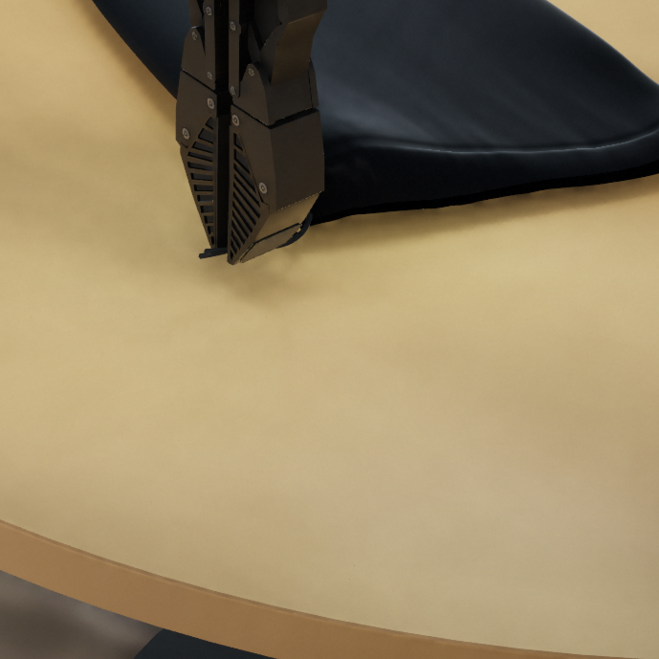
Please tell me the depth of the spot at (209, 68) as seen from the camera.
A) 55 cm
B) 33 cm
A) 55 cm
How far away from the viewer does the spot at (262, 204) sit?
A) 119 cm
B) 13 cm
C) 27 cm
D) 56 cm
D) 56 cm
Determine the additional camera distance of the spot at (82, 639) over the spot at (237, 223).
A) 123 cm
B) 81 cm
B) 81 cm
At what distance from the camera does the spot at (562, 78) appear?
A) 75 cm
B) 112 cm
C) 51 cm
A) 75 cm
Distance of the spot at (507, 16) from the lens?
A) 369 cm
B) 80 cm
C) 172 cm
B) 80 cm
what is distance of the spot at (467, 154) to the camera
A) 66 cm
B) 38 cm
A) 66 cm
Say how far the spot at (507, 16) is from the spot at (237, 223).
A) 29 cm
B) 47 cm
A) 29 cm
